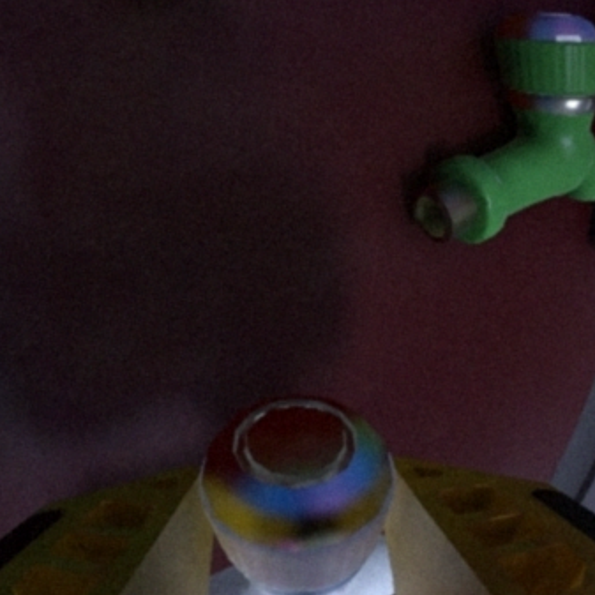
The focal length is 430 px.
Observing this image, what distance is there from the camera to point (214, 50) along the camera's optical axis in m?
0.095

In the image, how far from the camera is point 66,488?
113 millimetres

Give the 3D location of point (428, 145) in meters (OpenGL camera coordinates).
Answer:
(0.044, 0.052, -0.134)

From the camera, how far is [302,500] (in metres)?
0.063

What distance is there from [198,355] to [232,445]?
5.1 centimetres

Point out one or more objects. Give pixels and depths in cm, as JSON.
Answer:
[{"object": "green faucet", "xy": [564, 64], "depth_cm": 10.5}, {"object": "white faucet", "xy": [336, 477], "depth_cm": 6.6}]

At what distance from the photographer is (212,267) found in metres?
0.115

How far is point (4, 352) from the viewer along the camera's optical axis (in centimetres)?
9.4

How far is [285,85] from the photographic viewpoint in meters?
0.107

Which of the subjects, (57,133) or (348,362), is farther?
(348,362)

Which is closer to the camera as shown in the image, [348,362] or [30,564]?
[30,564]

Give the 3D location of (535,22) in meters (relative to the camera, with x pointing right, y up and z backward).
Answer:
(0.077, 0.091, -0.103)

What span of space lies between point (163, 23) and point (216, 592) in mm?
144

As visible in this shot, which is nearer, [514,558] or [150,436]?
[514,558]

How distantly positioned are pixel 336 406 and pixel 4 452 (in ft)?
0.329

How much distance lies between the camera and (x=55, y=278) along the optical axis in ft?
0.314

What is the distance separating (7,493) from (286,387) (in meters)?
0.101

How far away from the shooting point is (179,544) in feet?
0.202
